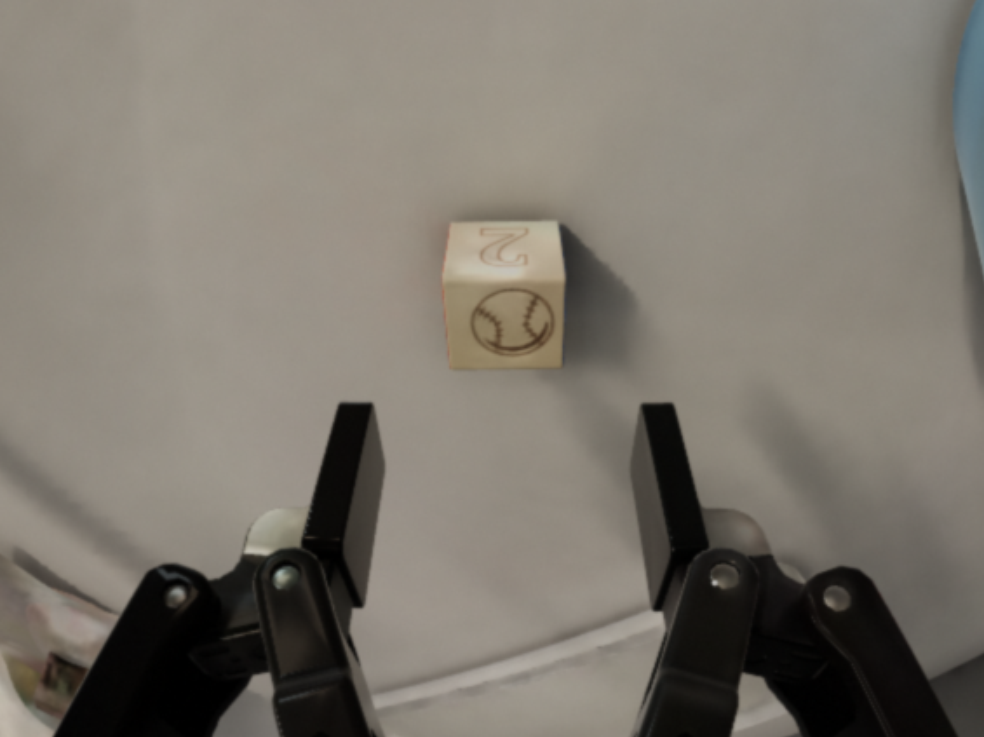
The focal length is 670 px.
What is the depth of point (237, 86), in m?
0.163
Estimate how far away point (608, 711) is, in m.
0.375
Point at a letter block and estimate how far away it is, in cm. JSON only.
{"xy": [497, 274], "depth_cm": 16.3}
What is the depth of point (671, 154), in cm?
17.6
